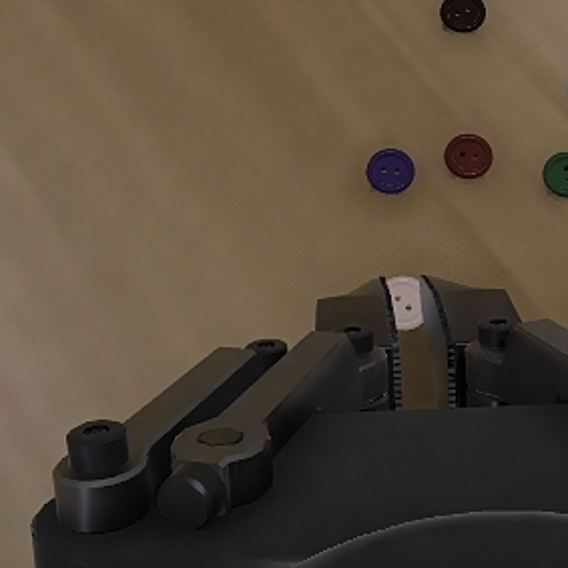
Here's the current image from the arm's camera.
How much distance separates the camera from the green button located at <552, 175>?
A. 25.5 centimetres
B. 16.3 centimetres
A. 25.5 centimetres
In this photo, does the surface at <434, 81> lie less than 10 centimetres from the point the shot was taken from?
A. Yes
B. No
B. No
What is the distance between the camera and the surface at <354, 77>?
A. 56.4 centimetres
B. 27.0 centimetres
B. 27.0 centimetres
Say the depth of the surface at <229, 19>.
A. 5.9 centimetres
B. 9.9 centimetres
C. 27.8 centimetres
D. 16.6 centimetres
C. 27.8 centimetres
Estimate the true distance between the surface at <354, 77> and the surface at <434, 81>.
2.0 centimetres
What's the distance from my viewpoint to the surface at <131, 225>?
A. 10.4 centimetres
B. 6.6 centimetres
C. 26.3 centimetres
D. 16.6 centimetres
C. 26.3 centimetres
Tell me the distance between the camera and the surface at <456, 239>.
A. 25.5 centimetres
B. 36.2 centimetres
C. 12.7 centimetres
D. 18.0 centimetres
A. 25.5 centimetres
